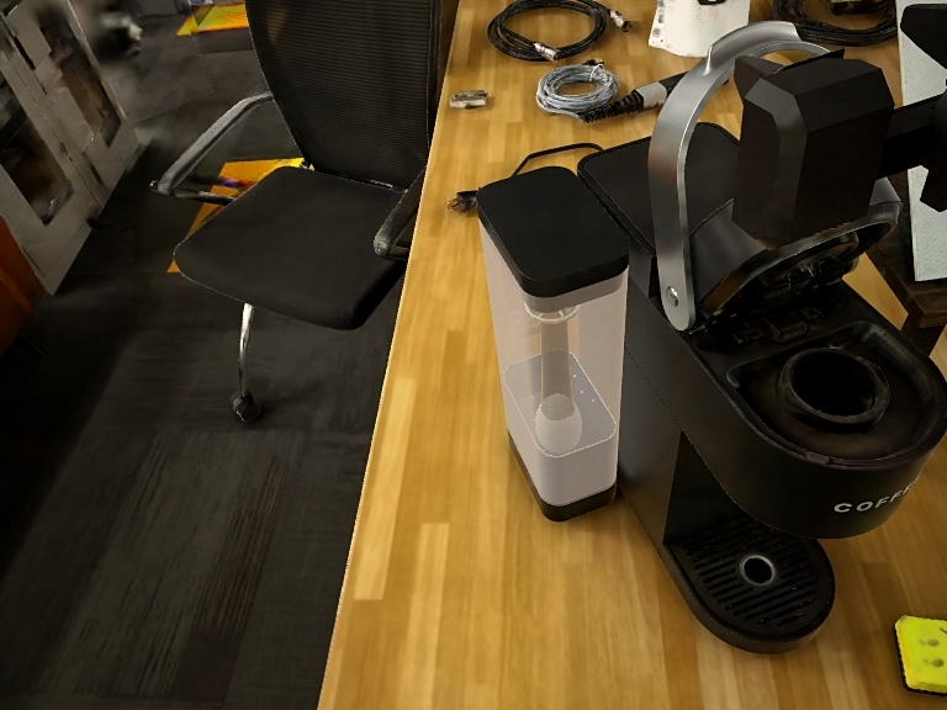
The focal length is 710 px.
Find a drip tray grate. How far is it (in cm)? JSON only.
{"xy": [697, 583], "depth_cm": 58.4}
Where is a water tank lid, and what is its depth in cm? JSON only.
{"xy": [591, 245], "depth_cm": 46.0}
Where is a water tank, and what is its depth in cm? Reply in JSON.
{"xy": [569, 439], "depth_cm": 57.2}
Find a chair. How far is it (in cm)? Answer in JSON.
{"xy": [295, 252], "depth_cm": 138.4}
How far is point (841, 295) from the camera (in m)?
0.452
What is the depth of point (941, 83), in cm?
52.7
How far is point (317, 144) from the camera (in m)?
1.603
